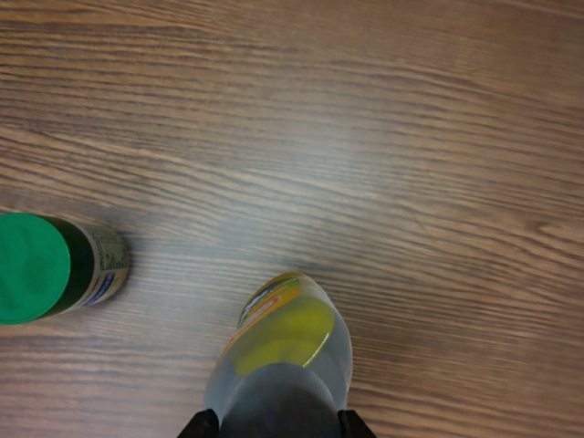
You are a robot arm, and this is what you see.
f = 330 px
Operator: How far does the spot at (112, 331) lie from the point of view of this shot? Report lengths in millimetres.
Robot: 280 mm.
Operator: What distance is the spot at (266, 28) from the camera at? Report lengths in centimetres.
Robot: 30.9 cm.
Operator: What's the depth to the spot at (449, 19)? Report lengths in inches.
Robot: 12.5 in.
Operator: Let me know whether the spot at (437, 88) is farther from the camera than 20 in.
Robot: No.
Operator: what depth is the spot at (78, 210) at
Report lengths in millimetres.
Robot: 288 mm.
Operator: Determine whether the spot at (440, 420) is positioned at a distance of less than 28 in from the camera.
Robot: Yes.
